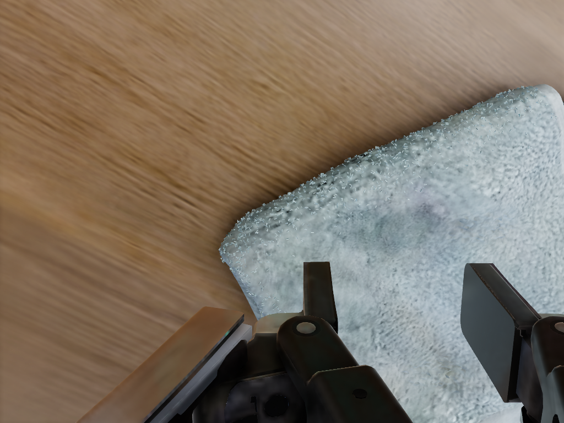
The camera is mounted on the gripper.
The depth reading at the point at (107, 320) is 27.4 cm.
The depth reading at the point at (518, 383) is 13.4 cm.
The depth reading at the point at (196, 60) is 24.9 cm.
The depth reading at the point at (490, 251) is 26.6 cm.
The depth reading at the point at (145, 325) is 27.7 cm.
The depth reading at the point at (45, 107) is 24.5 cm.
